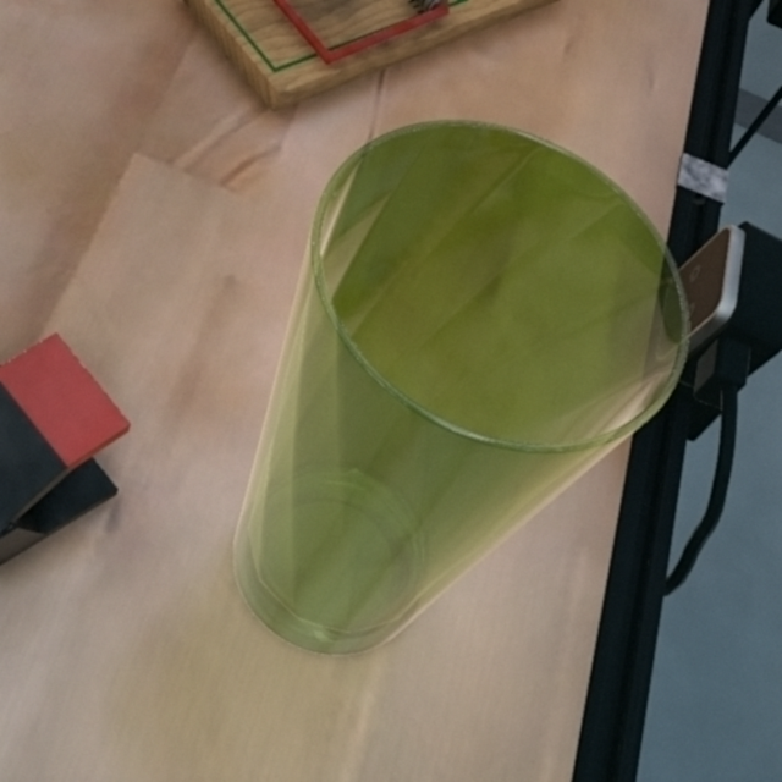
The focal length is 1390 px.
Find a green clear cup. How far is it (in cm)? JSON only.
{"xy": [491, 379], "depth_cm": 38.3}
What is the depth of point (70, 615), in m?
0.401
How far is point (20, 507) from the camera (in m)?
0.383
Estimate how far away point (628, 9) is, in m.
0.612
